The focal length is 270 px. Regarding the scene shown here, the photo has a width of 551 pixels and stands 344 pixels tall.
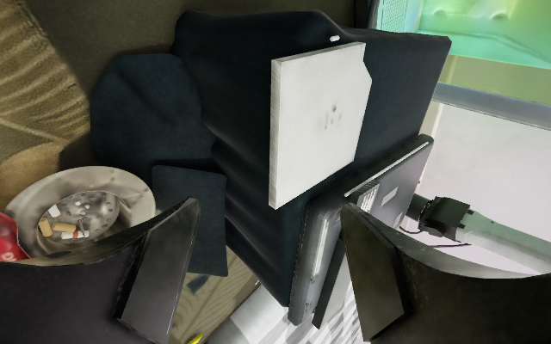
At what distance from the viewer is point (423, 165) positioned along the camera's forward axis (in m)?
0.48

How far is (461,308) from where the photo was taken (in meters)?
0.06

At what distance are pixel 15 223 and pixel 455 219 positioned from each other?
699 mm

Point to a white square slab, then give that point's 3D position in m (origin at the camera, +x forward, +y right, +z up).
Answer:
[319,138], at (0.237, 0.039, 0.029)

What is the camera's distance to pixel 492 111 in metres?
0.48

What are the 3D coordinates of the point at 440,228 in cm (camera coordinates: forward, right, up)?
(59.0, 36.1, -12.4)

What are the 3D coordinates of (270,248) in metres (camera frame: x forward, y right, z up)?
(0.333, -0.006, -0.094)

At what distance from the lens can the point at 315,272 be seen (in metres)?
0.32

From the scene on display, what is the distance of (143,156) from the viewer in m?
0.32

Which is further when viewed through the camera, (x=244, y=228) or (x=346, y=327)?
(x=346, y=327)

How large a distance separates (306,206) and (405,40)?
216mm

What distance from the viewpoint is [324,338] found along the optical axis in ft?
3.85

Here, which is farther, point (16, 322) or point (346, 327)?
point (346, 327)

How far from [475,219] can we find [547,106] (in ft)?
0.81

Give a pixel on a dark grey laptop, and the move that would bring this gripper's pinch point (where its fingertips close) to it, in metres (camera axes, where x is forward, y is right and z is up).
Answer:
(310,275), offset (0.181, 0.045, -0.111)

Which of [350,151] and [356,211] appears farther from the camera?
[350,151]

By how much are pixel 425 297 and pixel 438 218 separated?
0.61 metres

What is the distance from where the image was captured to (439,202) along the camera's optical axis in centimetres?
61.9

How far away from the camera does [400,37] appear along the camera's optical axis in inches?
11.79
